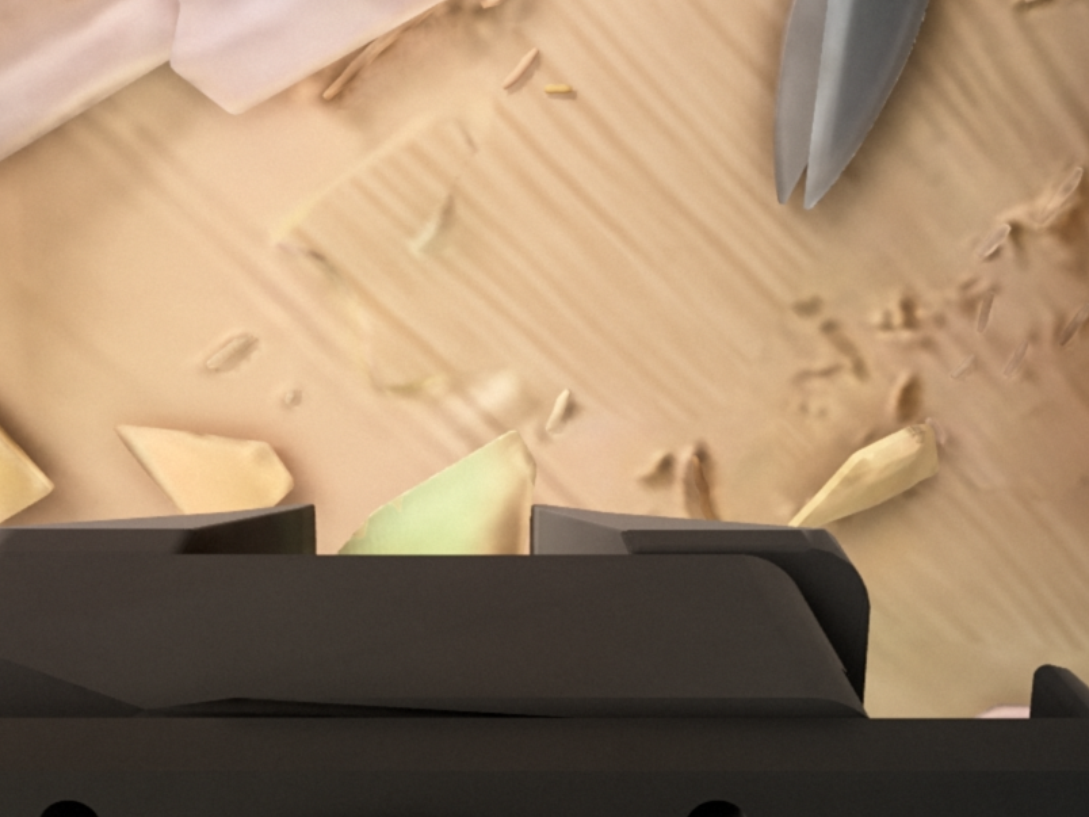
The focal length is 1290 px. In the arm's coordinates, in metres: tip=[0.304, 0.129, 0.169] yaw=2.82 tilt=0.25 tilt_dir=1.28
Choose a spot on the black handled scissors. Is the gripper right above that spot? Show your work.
Black handled scissors: at (837, 61)
Where the gripper would land: (425, 298)
Gap right in the image ≈ 0.073 m
Gap up in the image ≈ 0.051 m
Image right, in the arm's axes = (cos(yaw), sin(yaw)) = (cos(2.82), sin(2.82)) = (-0.949, 0.316)
Image up, in the arm's axes = (-sin(yaw), cos(yaw)) = (-0.316, -0.949)
Move = gap right · image right + gap up · image up = 0.073 · (-0.949, 0.316) + 0.051 · (-0.316, -0.949) = (-0.085, -0.025) m
Goal = tip + move = (0.304, 0.129) + (-0.085, -0.025) = (0.219, 0.104) m
Length of the move = √((-0.085)² + (-0.025)²) = 0.089 m
Lined up (within 0.02 m)? 0.089 ≥ 0.02, so no
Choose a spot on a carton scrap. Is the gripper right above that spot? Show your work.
Carton scrap: at (877, 478)
Where the gripper would land: (425, 298)
Gap right in the image ≈ 0.089 m
Gap up in the image ≈ -0.033 m
Image right, in the arm's axes = (cos(yaw), sin(yaw)) = (cos(2.82), sin(2.82)) = (-0.949, 0.316)
Image up, in the arm's axes = (-sin(yaw), cos(yaw)) = (-0.316, -0.949)
Move = gap right · image right + gap up · image up = 0.089 · (-0.949, 0.316) + (-0.033) · (-0.316, -0.949) = (-0.074, 0.059) m
Goal = tip + move = (0.304, 0.129) + (-0.074, 0.059) = (0.230, 0.188) m
Length of the move = √((-0.074)² + 0.059²) = 0.095 m
Lined up (within 0.02 m)? 0.095 ≥ 0.02, so no
